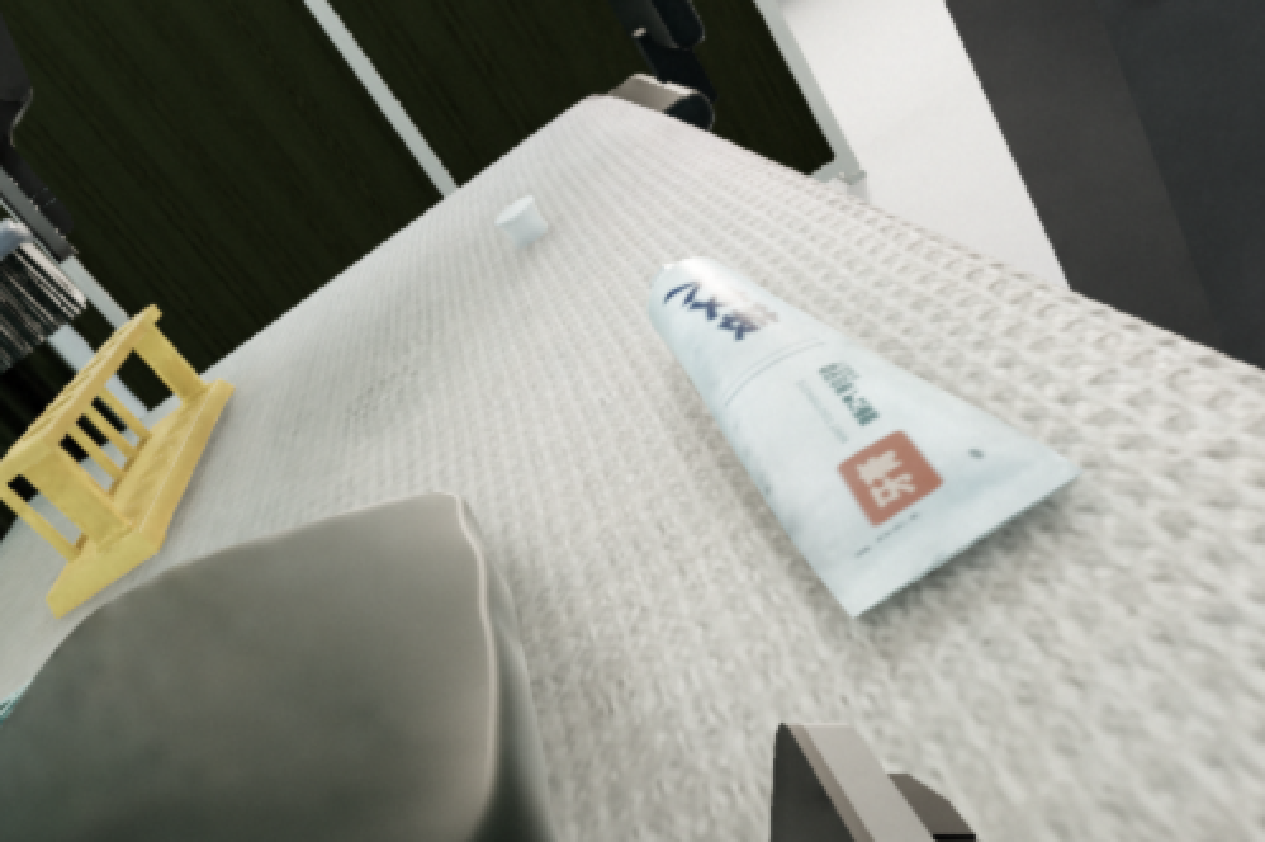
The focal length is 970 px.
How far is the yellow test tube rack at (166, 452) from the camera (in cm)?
58.8
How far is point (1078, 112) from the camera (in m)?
0.473
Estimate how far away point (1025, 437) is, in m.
0.204
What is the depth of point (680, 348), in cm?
29.9
